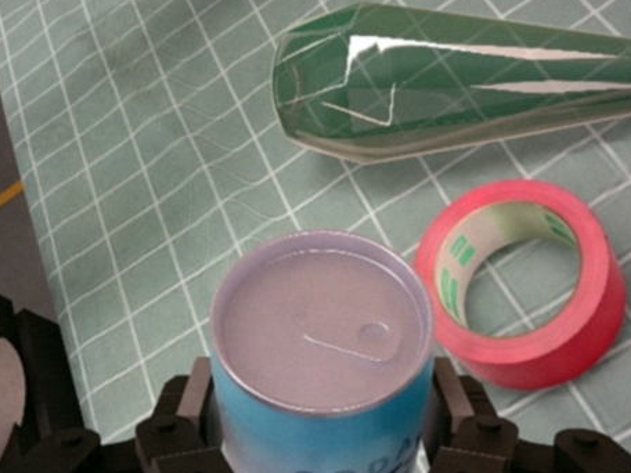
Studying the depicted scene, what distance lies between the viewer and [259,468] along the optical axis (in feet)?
0.63

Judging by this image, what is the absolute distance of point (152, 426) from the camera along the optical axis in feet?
0.56

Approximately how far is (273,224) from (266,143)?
0.07 metres

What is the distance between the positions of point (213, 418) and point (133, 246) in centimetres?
44.3

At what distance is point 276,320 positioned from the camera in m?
0.19

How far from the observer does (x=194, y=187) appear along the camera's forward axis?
2.027 feet

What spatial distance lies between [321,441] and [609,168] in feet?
1.14

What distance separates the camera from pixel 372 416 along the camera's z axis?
0.17 meters

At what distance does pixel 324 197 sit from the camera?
557 millimetres

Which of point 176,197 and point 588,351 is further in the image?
point 176,197

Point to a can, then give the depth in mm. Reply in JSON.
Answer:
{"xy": [291, 332], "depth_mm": 184}

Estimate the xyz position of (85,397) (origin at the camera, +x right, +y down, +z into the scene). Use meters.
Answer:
(-0.161, 0.113, 0.580)

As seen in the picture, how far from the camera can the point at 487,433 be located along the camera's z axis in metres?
0.17

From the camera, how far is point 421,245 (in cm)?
45.1

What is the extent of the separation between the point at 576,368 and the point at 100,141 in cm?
43.7

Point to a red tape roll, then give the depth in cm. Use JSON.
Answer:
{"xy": [527, 212], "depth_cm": 44.3}

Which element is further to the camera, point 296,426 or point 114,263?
point 114,263

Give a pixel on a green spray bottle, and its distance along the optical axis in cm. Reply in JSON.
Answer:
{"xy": [335, 72], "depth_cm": 46.9}

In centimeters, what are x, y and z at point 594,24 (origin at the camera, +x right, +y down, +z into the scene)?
(17.2, -13.1, 51.5)

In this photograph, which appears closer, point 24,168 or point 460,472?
point 460,472
